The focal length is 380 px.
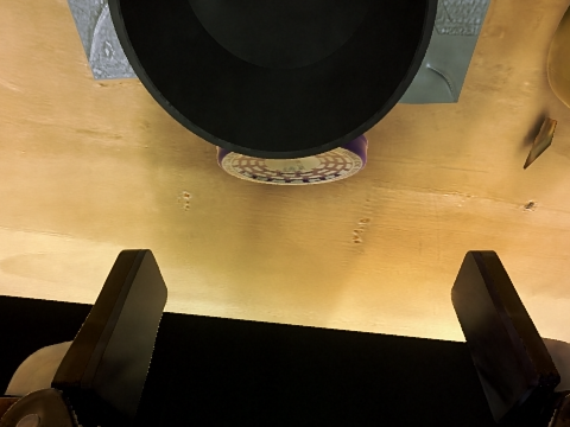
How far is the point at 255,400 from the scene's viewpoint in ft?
1.54

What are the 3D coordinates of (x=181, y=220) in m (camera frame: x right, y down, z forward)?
(-0.061, 0.004, 0.230)

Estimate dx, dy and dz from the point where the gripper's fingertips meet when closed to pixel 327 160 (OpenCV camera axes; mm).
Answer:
(11, -30, 49)

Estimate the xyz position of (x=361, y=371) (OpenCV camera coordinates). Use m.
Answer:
(0.110, 0.227, 0.542)

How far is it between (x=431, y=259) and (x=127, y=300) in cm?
20.7

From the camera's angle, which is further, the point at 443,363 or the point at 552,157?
the point at 443,363

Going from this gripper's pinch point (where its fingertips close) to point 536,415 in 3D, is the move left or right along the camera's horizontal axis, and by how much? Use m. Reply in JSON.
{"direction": "right", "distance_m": 0.048}

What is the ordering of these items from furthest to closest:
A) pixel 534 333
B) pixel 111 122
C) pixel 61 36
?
pixel 111 122 > pixel 61 36 > pixel 534 333

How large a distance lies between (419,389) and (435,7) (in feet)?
1.85

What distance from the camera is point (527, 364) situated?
76 mm

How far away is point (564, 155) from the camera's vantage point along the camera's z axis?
0.19m

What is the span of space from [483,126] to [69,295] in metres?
0.29

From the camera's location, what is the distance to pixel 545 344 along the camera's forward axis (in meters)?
0.08

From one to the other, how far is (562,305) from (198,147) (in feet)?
0.94

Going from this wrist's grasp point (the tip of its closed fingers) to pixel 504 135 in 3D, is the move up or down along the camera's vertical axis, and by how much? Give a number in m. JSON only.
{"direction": "up", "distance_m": 0.046}

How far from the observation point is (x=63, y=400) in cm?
7.3

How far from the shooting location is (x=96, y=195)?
0.22 m

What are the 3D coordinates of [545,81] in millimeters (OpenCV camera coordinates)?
(118, -60, 168)

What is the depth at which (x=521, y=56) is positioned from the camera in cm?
16.1

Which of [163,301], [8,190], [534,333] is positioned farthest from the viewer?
[8,190]

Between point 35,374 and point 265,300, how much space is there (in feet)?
0.68

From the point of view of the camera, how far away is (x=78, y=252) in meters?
0.25

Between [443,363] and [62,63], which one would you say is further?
[443,363]

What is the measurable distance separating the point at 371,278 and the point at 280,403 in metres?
0.28

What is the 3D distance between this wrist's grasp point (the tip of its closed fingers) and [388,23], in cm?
7.3

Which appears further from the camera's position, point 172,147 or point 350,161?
point 172,147

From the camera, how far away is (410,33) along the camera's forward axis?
4.02 inches
